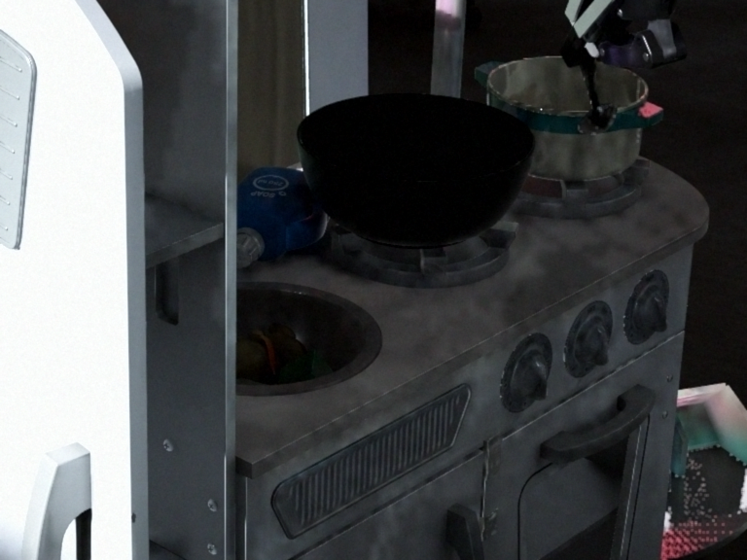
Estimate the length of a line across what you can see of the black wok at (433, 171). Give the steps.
Real size ≈ 15.8 cm
Edge pixels: (303, 171), (528, 171)
Size in the image = 528 − 303 = 225 px
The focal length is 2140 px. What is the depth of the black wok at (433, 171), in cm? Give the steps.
Distance from the camera = focal length × real size / size in the image = 2140 × 15.8 / 225 = 150.3 cm
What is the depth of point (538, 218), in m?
1.64
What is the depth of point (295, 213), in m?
1.55
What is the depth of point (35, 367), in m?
0.89
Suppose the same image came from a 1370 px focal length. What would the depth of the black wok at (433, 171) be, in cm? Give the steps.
Distance from the camera = focal length × real size / size in the image = 1370 × 15.8 / 225 = 96.2 cm
